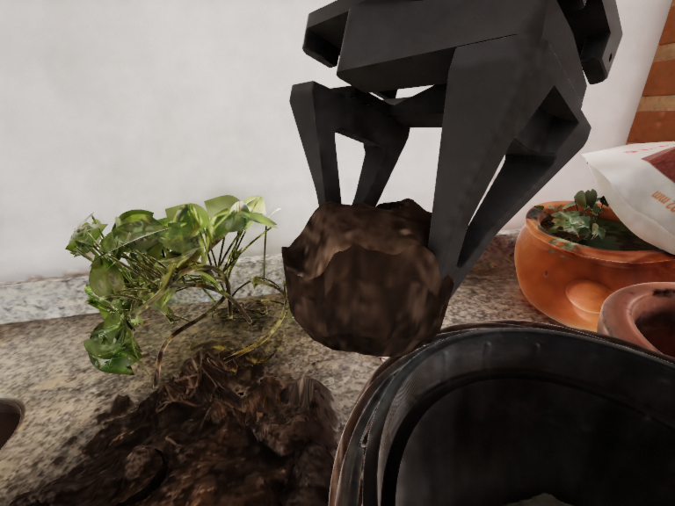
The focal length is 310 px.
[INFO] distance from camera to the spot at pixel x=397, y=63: 9.6 cm
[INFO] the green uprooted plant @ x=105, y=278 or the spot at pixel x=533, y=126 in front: the spot at pixel x=533, y=126
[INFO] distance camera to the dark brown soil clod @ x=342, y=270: 10.8 cm
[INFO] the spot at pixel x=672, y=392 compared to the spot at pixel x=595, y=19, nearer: the spot at pixel x=595, y=19
